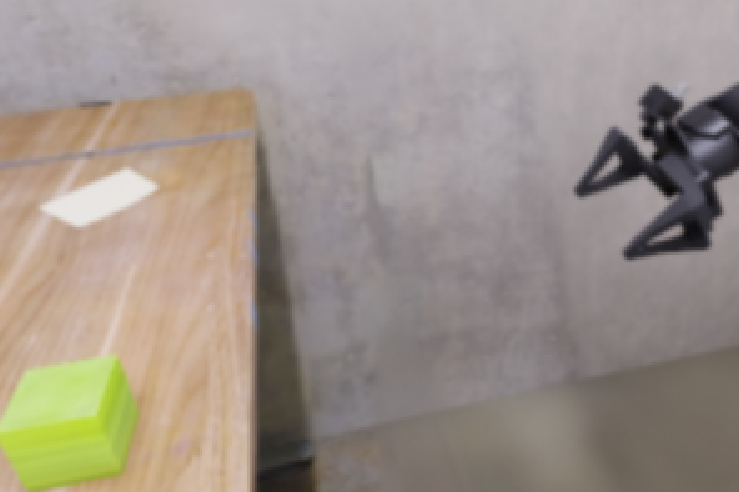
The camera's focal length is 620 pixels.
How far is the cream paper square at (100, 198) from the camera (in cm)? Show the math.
Real span ≈ 10.1 cm
Edge pixels: (60, 217), (144, 179)
Apparent span = √((144 − 60)² + (217 − 179)²) = 92 px
Depth = focal length × real span / apparent span = 620 × 10.1 / 92 = 68.1 cm
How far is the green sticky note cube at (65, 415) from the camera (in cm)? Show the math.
Real span ≈ 7.5 cm
Edge pixels: (56, 364), (78, 484)
Apparent span = √((78 − 56)² + (484 − 364)²) = 122 px
Depth = focal length × real span / apparent span = 620 × 7.5 / 122 = 38.1 cm
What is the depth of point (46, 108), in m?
1.006
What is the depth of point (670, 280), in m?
1.537
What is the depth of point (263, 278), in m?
1.249
